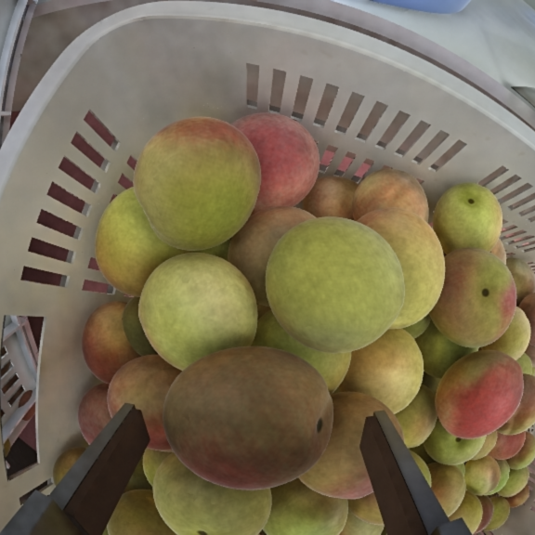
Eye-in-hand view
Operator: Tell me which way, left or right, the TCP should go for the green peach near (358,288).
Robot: Right
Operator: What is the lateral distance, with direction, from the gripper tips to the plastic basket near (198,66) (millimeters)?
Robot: Left by 33 millimeters
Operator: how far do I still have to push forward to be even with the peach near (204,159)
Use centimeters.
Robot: 2.6 centimeters
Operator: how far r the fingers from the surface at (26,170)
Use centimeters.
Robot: 13.3 centimeters
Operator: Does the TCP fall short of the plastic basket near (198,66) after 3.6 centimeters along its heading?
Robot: Yes
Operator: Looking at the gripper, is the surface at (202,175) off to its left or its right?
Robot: Left
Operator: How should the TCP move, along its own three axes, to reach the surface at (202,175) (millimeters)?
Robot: Left by 17 millimeters, up by 82 millimeters, forward by 26 millimeters
